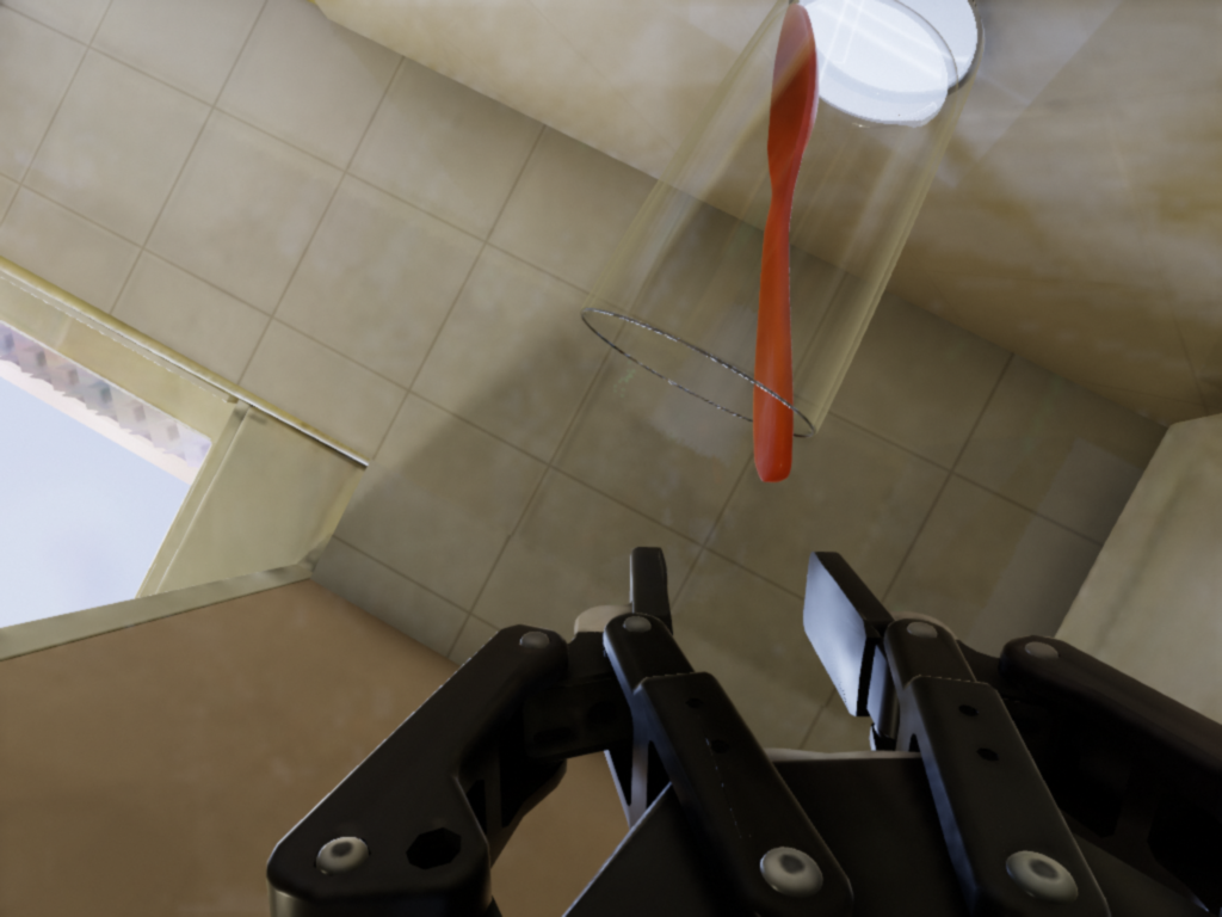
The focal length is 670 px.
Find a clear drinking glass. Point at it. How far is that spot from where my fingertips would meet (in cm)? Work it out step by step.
Where the fingertips would meet: at (731, 583), depth ≈ 17.0 cm
Clear drinking glass: at (770, 174), depth ≈ 18.2 cm
Ahead = object depth - fingertip depth = 18.2 - 17.0 = 1.2 cm
Right of the fingertips ≈ 1.3 cm
Down from the fingertips ≈ -10.9 cm
Straight-line distance = √(ahead² + right² + down²) = √(1.2² + 1.3² + (-10.9)²) = 11.0 cm
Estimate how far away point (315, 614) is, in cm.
39.9
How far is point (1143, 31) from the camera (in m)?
0.179
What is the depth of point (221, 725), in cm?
26.6
